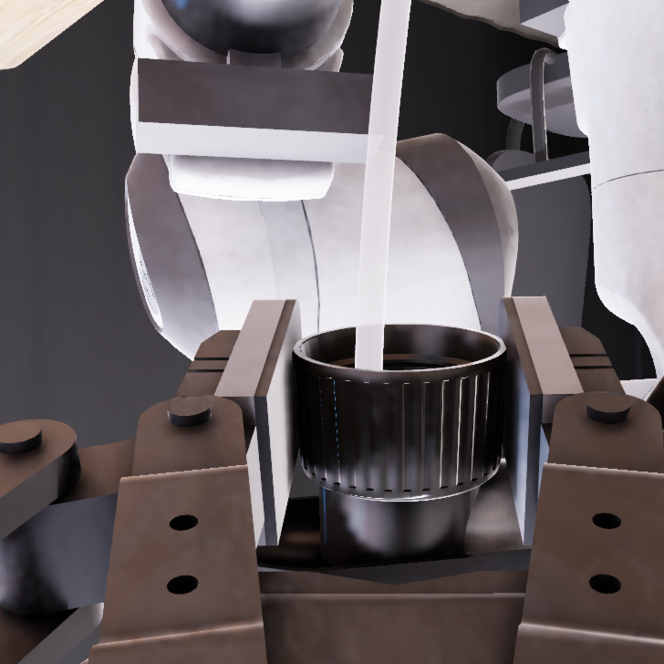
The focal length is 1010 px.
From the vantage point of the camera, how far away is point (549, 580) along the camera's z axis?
7.8 cm

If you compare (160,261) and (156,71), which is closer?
(156,71)

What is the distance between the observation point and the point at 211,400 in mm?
122

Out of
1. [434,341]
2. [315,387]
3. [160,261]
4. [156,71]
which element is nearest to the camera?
[315,387]

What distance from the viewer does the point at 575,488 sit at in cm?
9.1

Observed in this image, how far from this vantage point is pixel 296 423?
15.5 centimetres

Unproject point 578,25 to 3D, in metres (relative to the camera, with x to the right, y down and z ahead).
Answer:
(0.177, -0.220, 0.725)

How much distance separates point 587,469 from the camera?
9.4 centimetres

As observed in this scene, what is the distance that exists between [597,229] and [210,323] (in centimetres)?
37.2

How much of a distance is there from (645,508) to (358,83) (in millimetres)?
316

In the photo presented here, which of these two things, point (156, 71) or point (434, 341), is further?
point (156, 71)

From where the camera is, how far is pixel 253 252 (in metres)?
0.44

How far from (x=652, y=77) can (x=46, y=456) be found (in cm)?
64.6

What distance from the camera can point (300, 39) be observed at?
1.297 feet

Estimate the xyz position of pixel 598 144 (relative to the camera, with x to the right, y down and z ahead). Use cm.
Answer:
(19.0, -13.3, 71.4)

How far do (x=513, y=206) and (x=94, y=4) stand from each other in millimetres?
441

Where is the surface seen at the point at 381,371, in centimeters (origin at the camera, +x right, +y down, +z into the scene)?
(0.7, 0.5, 13.6)

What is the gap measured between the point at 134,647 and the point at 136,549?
0.02m

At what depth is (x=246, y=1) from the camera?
14.31 inches

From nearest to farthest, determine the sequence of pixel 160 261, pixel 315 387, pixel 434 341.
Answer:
pixel 315 387, pixel 434 341, pixel 160 261

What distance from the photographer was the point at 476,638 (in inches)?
3.21

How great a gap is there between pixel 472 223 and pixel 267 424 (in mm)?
349
